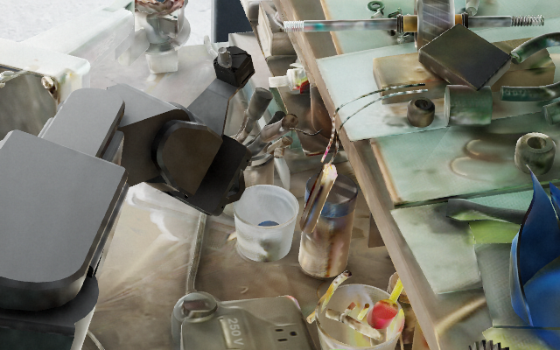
How far into the scene is the blue banded jar @ (324, 253), counting from the camera?
A) 203.8 centimetres
B) 34.9 centimetres
C) 62.8 centimetres
D) 113.1 centimetres
D
So how much further back is the translucent cup @ (245, 213) than the dark handle @ (465, 208), then?
A) 83.8 centimetres
B) 51.2 centimetres
B
Depth to the silver rotor @ (440, 14), please.
A) 43.9 centimetres
B) 77.6 centimetres
C) 24.8 centimetres
D) 137.3 centimetres
B
If you measured from the camera, would the blue curved shell @ (534, 227) or the dark rectangular block @ (473, 56) be closer?
A) the dark rectangular block
B) the blue curved shell
B
